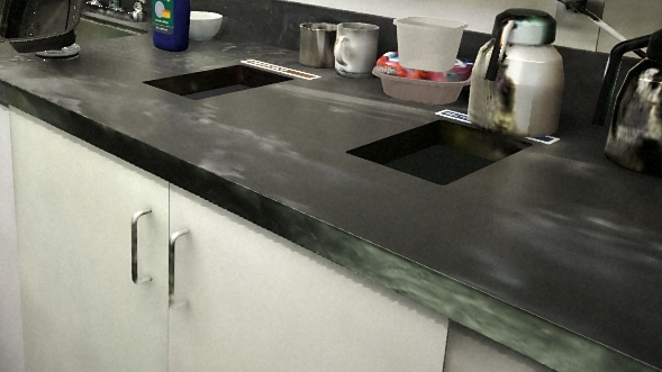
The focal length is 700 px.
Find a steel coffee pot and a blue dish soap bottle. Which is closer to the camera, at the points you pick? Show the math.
Steel coffee pot: pixel (514, 74), depth ≈ 96.4 cm
Blue dish soap bottle: pixel (166, 28), depth ≈ 145.0 cm
Compare the depths: 96.4 < 145.0
Closer: steel coffee pot
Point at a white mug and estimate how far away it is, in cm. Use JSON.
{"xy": [361, 63], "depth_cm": 127.6}
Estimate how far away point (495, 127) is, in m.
0.994
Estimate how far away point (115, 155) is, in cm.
97.1
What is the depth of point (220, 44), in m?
1.557
